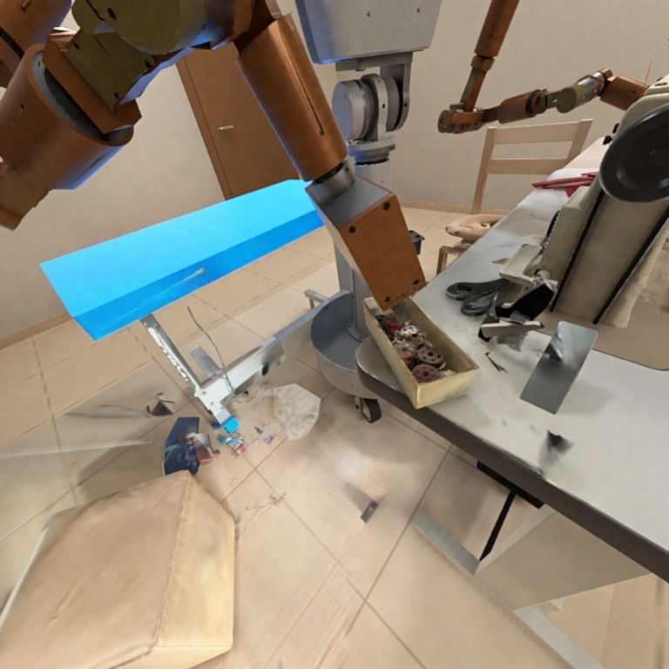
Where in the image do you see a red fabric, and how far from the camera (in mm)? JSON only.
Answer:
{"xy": [569, 191], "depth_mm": 673}

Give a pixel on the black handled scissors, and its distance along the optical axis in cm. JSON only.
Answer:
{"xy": [476, 289], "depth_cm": 38.9}

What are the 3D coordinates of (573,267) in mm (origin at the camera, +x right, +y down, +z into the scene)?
(282, -79, 310)

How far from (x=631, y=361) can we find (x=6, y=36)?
731 mm

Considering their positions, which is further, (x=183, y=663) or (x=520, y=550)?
(x=183, y=663)

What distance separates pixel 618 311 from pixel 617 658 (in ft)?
2.795

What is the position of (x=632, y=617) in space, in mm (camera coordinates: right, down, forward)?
(708, 671, 624)

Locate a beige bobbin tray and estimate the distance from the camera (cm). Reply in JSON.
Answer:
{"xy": [450, 381], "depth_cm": 24.4}

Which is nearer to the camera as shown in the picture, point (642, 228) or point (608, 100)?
point (642, 228)

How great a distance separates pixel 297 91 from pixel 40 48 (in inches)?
6.60

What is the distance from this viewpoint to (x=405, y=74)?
0.581 meters

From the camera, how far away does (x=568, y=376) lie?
0.784ft

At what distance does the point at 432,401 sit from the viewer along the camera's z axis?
0.260 metres

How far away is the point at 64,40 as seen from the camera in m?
0.161

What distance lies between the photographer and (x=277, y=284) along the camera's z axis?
84.94 inches

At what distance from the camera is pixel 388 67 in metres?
0.611

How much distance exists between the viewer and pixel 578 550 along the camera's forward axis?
35.3cm

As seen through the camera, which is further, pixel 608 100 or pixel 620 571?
pixel 608 100

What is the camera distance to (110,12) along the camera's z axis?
0.109 m

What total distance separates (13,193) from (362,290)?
75.0 centimetres
